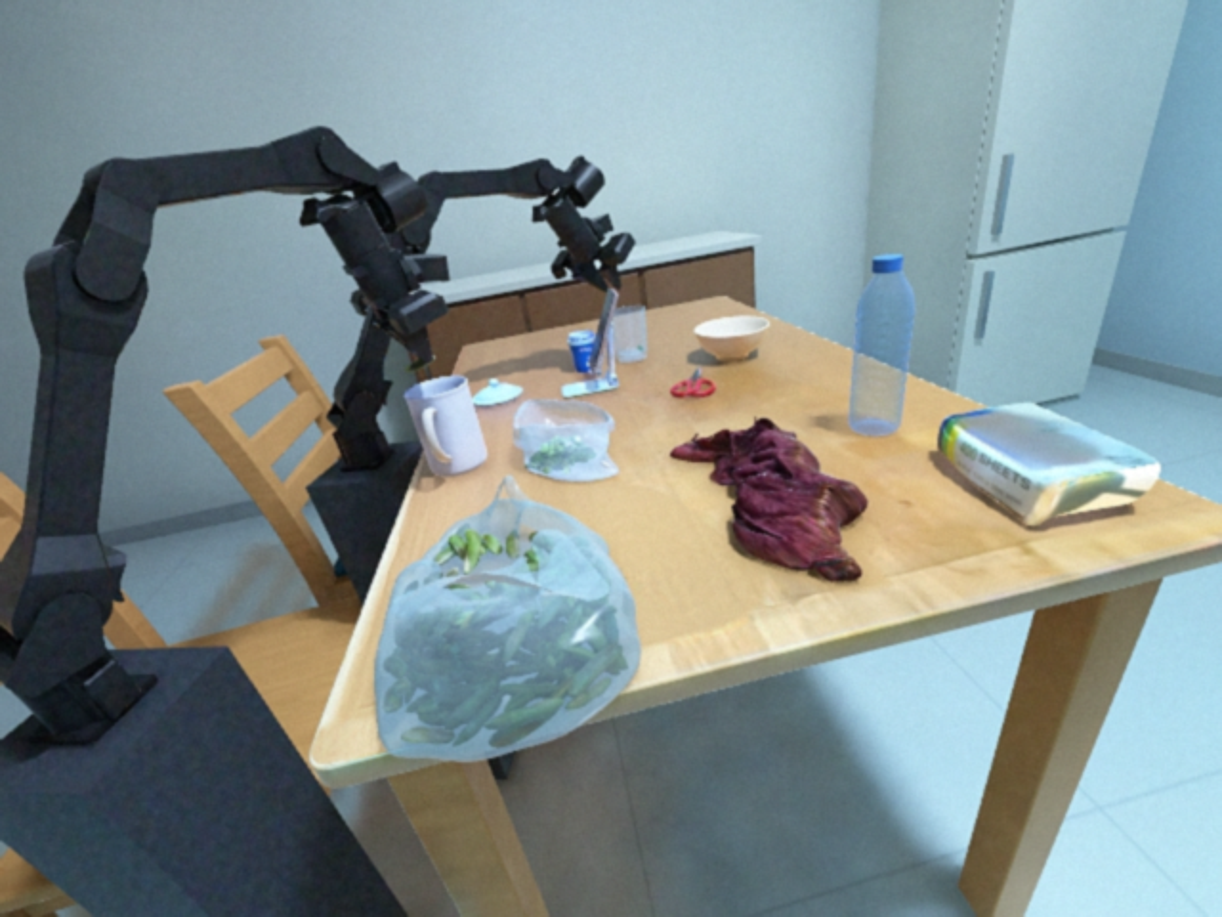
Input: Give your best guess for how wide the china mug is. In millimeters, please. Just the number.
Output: 84
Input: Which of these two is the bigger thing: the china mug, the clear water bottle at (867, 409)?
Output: clear water bottle
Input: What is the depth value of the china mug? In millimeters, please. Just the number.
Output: 736
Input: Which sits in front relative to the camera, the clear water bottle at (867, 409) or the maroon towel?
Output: maroon towel
